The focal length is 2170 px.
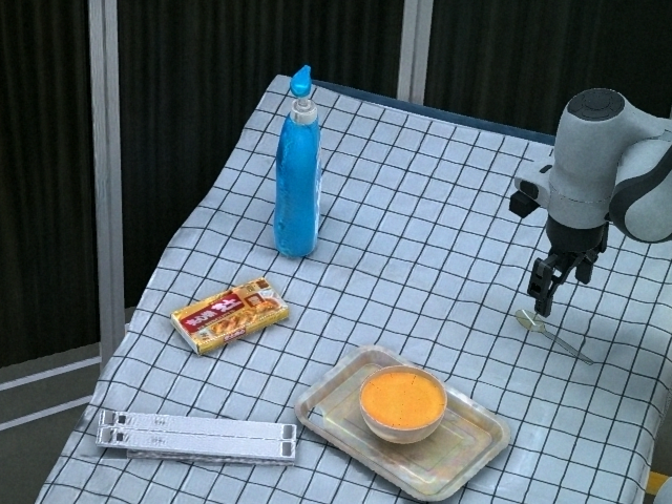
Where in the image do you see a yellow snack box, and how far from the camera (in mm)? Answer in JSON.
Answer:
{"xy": [196, 323], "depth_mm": 2974}

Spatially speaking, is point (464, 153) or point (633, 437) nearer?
point (633, 437)

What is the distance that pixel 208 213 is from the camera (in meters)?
3.173

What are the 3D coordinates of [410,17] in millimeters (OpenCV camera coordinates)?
(122, -386, 3562)

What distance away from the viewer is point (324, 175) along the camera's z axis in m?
3.247

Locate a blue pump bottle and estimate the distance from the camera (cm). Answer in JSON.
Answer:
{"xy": [291, 213], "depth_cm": 305.8}

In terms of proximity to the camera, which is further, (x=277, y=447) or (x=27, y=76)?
(x=27, y=76)

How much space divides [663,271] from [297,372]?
56.9 centimetres

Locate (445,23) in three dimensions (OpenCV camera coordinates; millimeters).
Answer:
(182, -379, 3600)

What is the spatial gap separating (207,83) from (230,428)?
83.3 centimetres

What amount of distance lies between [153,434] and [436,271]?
0.520m

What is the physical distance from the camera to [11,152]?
3.394 m

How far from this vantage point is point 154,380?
2.917 metres

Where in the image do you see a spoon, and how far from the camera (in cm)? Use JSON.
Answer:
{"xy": [521, 316], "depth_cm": 303.3}

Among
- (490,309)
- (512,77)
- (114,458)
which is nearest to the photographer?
(114,458)

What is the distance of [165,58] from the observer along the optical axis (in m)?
3.429

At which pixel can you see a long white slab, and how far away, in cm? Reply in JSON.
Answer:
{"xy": [278, 443], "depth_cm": 282.5}

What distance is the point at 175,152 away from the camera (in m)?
3.569

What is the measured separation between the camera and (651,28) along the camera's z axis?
147.57 inches

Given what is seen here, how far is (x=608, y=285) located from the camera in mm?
3101

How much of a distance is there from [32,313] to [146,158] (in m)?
0.339
